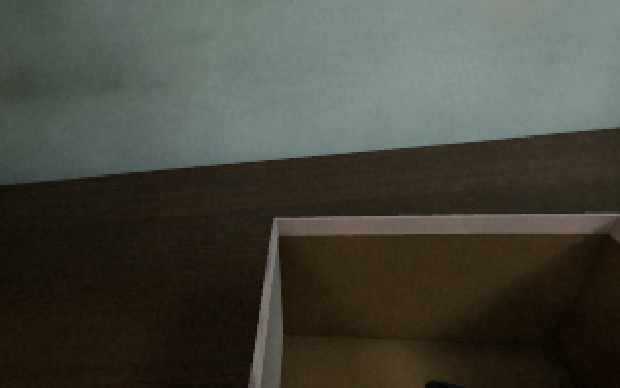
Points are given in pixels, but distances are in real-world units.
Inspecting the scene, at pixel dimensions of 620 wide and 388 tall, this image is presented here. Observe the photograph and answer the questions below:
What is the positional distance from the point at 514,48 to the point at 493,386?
48.3 cm

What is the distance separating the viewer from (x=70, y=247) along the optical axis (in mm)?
406

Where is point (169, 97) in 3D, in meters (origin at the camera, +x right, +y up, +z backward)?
(-0.200, 0.125, -0.563)

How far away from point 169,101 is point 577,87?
21.42 inches

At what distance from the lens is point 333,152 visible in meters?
0.64

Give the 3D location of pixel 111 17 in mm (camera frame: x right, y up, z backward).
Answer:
(-252, 210, -512)

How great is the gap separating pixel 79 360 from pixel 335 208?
31.4cm

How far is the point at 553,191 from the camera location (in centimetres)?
52.8

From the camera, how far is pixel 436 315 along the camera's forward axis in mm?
293

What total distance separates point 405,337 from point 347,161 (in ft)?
1.14

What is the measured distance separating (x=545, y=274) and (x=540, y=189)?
27.8 centimetres

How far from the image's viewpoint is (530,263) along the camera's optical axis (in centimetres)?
27.6

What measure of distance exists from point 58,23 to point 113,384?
458 mm

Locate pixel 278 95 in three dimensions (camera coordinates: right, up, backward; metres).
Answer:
(-0.056, 0.124, -0.593)

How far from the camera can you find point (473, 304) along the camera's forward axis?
28.9cm

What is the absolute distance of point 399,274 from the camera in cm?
27.8

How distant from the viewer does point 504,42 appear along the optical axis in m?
0.63

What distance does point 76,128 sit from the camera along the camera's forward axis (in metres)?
0.55
